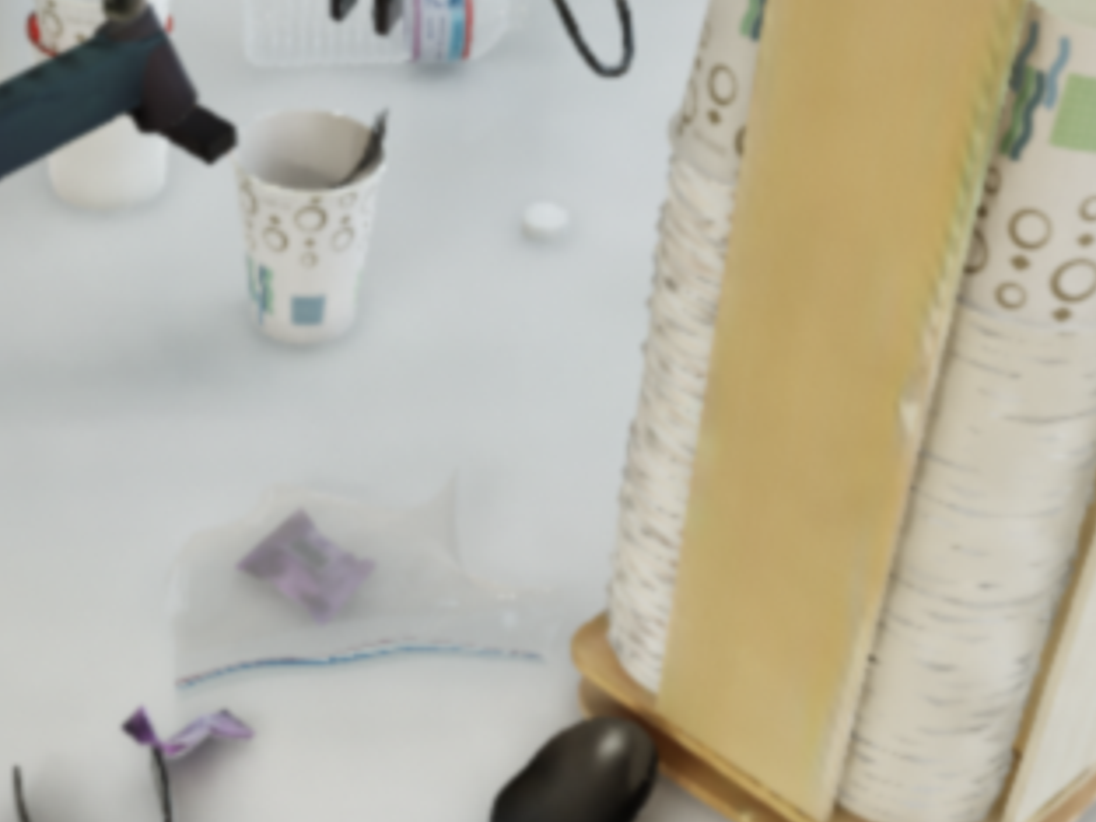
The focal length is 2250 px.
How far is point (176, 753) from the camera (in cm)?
102.3
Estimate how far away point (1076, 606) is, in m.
0.904
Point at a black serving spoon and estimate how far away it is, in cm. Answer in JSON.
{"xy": [597, 771], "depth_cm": 103.8}
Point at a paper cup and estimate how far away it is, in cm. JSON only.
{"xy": [309, 253], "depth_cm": 125.2}
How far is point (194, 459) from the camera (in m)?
1.228
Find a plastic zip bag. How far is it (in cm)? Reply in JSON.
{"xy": [341, 575], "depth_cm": 111.8}
